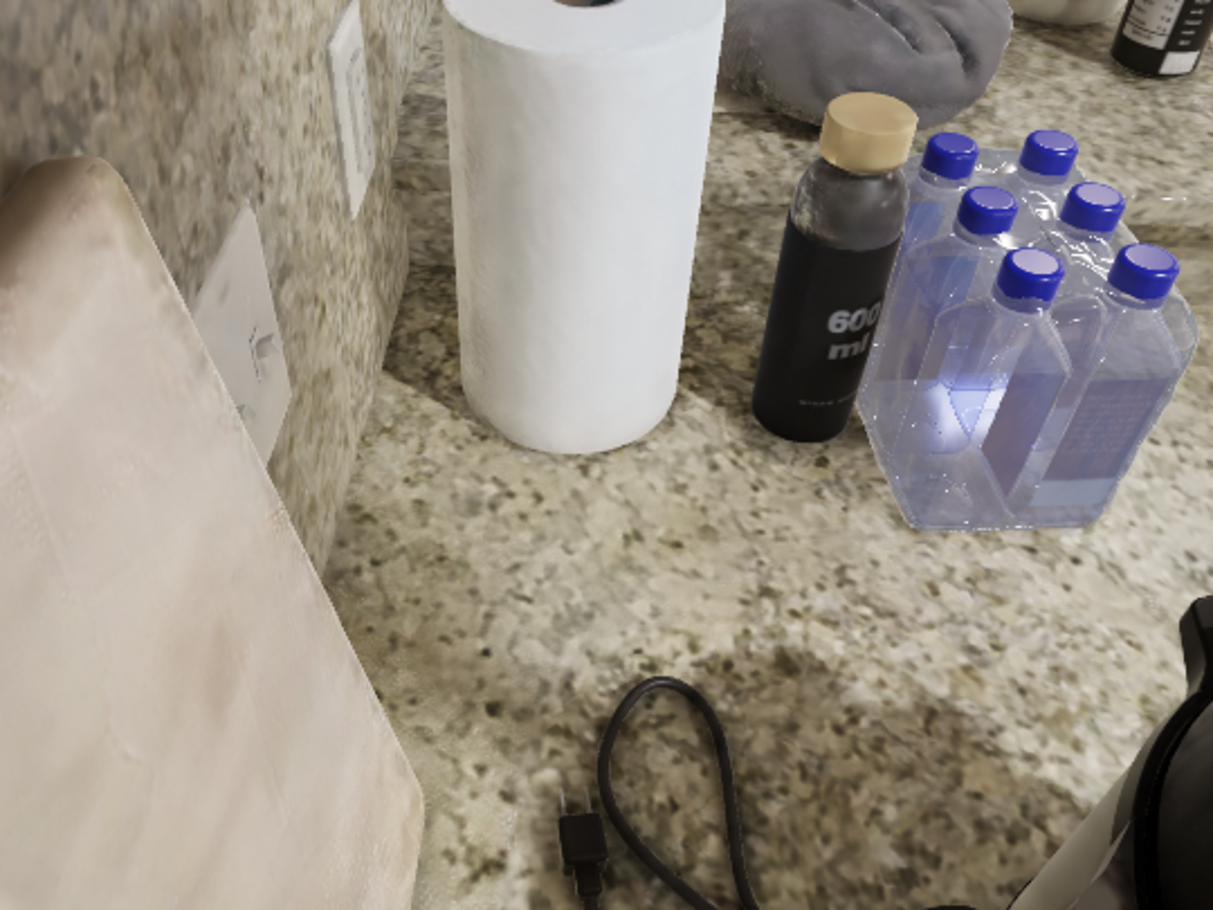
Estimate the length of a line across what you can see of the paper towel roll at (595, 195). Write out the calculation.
Actual size: about 14.6 cm
Opposite edges: (451, 195), (700, 195)
Size in pixels = 700 - 451 = 249 px
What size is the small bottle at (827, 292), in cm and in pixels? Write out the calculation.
Actual size: about 23.0 cm
Opposite edges: (791, 440), (877, 94)
Size in pixels = sqrt((877 - 791)^2 + (440 - 94)^2) = 357 px
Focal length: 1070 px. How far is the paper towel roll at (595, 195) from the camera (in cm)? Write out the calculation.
Distance from the camera = focal length * actual size / size in pixels = 1070 * 14.6 / 249 = 62.7 cm
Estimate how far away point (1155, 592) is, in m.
0.637
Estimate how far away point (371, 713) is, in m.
0.468
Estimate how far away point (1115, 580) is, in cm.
64.4
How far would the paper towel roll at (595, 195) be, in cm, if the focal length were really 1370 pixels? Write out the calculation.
Distance from the camera = focal length * actual size / size in pixels = 1370 * 14.6 / 249 = 80.3 cm
